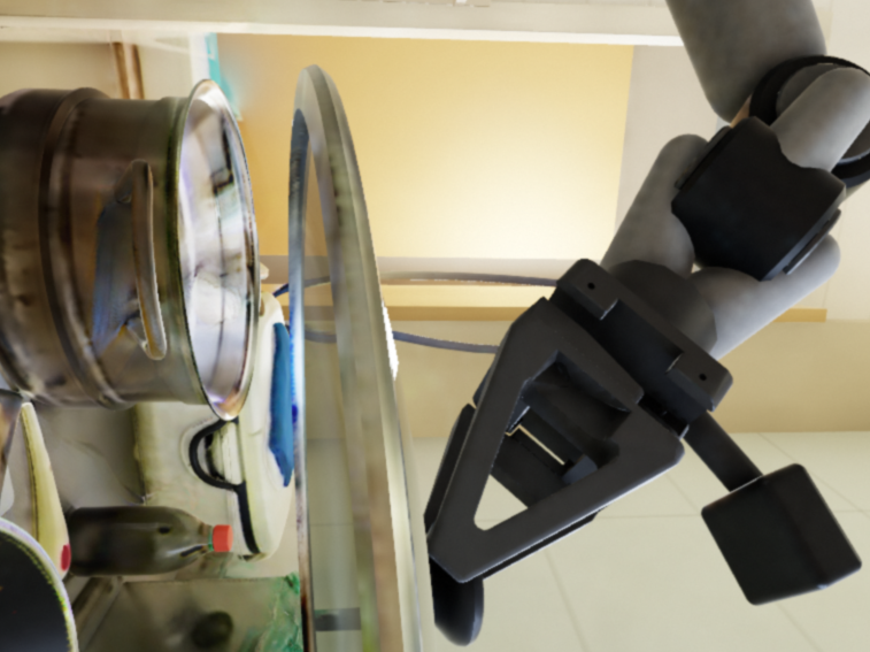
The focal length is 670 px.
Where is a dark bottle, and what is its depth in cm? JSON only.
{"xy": [136, 532], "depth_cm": 61.3}
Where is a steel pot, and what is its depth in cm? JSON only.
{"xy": [78, 273], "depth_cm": 48.2}
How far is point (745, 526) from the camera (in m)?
0.247
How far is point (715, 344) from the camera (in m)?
0.268
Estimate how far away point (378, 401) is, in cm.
7.7
